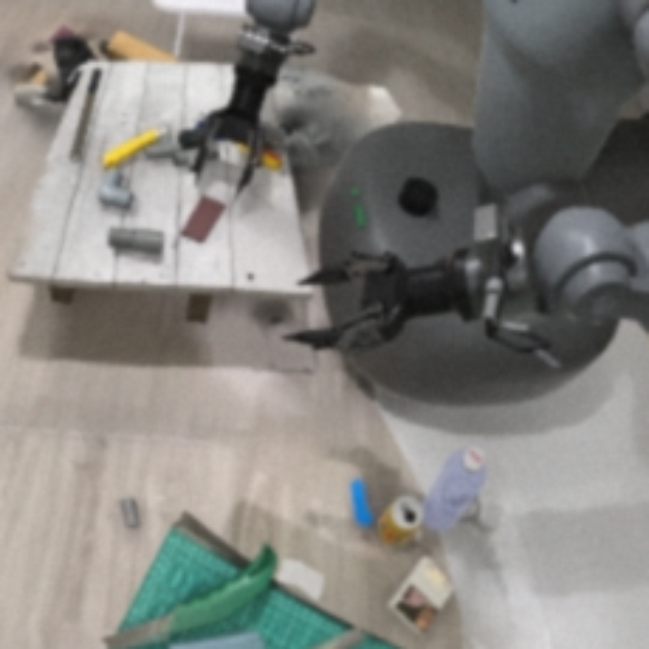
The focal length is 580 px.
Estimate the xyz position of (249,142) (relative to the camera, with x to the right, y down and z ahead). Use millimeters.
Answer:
(-105, -258, 790)

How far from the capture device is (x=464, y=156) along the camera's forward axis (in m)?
1.02

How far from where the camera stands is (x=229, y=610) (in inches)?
22.01

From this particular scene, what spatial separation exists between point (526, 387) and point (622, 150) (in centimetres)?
40.5

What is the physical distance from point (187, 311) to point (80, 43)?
0.71 metres

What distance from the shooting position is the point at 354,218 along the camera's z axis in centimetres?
91.6

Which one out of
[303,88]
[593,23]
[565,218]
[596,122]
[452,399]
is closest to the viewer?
[565,218]

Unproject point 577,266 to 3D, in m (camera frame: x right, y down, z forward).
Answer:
(0.208, -0.038, 0.448)

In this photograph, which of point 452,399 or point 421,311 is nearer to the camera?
point 421,311

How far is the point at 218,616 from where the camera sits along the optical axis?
55.3 cm

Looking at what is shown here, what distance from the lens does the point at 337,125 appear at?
1.33 metres

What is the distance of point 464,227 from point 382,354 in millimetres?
242

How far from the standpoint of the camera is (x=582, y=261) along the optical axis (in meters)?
0.44

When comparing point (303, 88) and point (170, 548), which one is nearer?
point (170, 548)

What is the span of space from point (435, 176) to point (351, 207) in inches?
6.54

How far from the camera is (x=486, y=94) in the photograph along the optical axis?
73.6cm

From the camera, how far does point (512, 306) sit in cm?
49.4
